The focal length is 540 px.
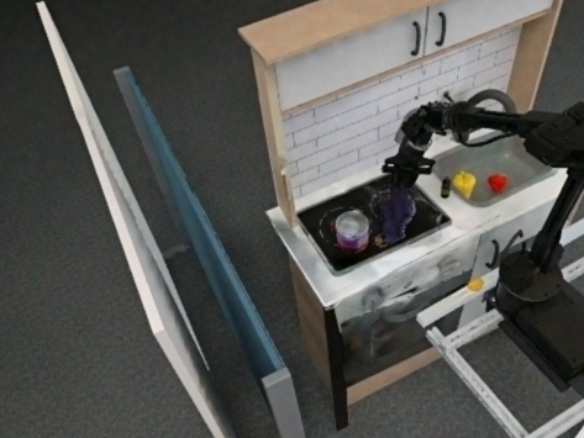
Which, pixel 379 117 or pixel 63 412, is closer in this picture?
pixel 379 117

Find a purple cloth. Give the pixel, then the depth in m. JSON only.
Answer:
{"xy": [393, 207], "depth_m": 1.091}

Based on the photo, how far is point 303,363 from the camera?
5.511 feet

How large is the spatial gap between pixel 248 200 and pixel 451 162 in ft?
3.479

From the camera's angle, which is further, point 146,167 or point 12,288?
point 146,167

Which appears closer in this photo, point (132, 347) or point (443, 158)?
point (443, 158)

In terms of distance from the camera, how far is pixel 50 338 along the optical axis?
183.2 cm

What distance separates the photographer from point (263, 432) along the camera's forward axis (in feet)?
5.079

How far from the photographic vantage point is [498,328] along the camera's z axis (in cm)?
169.4

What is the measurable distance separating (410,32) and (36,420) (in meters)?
1.540

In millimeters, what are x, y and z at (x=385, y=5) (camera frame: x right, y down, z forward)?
(150, -343, 876)

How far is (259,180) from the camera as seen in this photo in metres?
2.245

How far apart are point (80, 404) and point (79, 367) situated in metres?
0.132

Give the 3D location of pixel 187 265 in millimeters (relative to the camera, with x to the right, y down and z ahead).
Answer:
(-389, 174, 1984)

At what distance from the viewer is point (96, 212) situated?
87.34 inches

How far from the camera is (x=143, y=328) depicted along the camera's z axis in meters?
1.821

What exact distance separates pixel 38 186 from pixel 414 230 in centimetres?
186.6

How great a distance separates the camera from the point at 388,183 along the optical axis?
1.208 meters
